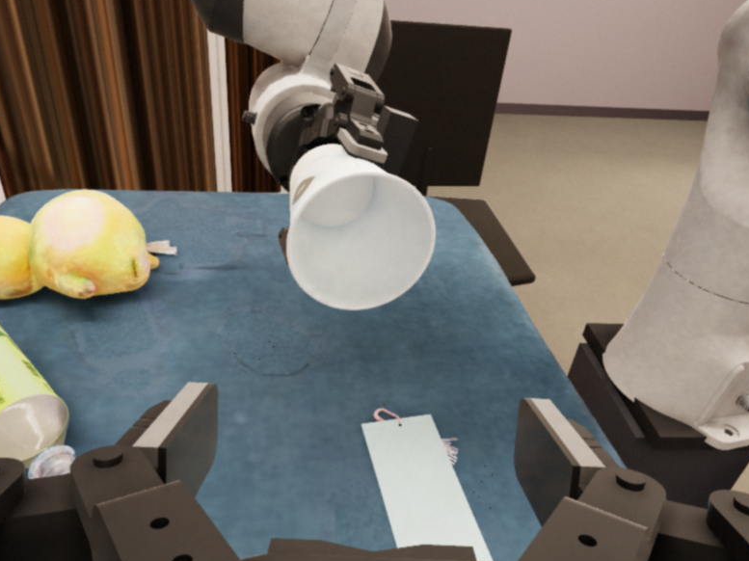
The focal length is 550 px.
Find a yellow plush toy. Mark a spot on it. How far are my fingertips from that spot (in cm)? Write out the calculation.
Where the fingertips would meet: at (368, 418), depth: about 15.0 cm
Yellow plush toy: at (93, 228), depth: about 58.8 cm
Forward = object depth - fingertip depth = 58.8 - 15.0 = 43.8 cm
Right of the fingertips: about -30.2 cm
Down from the fingertips: about -7.3 cm
Straight-line distance = sqrt(forward^2 + right^2 + down^2) = sqrt(43.8^2 + (-30.2)^2 + (-7.3)^2) = 53.7 cm
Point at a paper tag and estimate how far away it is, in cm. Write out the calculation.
Pixel: (430, 484)
Edge pixels: (384, 503), (458, 481)
Size in pixels = sqrt((458 - 384)^2 + (503 - 481)^2) = 77 px
Real size: about 6.8 cm
Distance from the camera = focal length * real size / size in pixels = 550 * 6.8 / 77 = 48.6 cm
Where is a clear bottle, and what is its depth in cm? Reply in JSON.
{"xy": [7, 391], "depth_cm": 43.0}
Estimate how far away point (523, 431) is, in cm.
14.1
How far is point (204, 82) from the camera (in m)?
1.35
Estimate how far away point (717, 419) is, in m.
0.53
